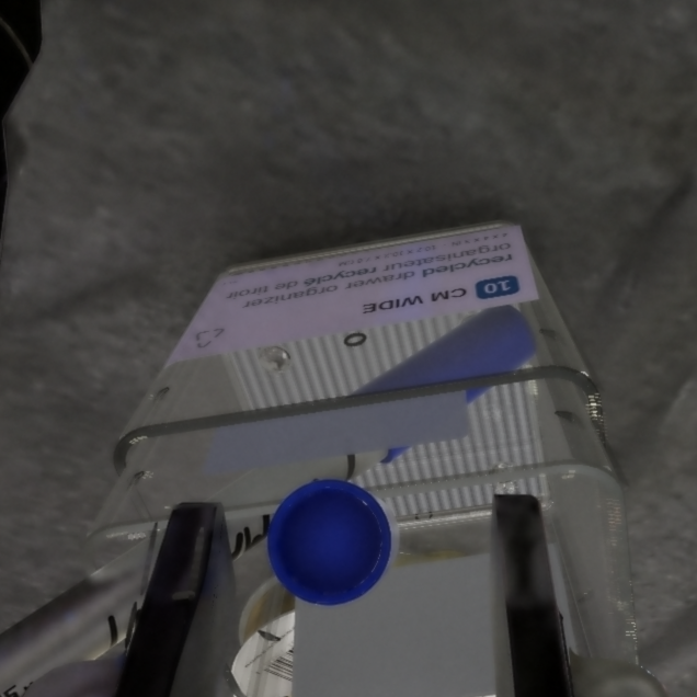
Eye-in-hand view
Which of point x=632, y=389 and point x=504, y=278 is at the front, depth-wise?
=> Point x=504, y=278
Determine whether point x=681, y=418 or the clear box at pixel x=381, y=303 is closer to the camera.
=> The clear box at pixel x=381, y=303
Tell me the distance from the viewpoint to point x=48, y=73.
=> 23.9 centimetres
